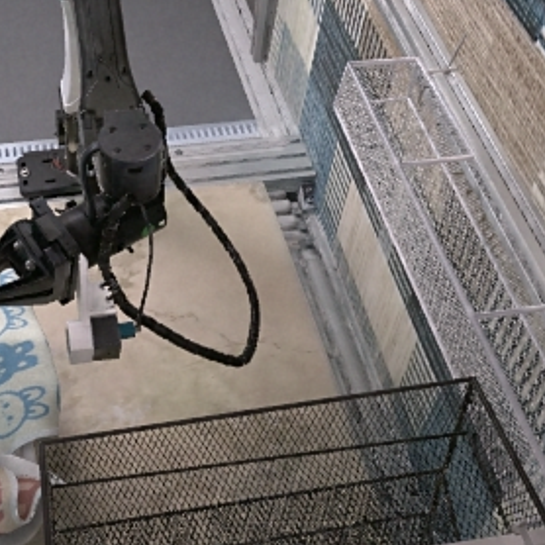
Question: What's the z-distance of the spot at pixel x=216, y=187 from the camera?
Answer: 1.33 metres

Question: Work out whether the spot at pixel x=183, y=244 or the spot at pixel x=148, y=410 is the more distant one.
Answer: The spot at pixel x=183, y=244

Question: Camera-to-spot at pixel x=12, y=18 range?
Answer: 1.54 metres

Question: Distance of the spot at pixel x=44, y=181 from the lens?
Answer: 1.28 metres

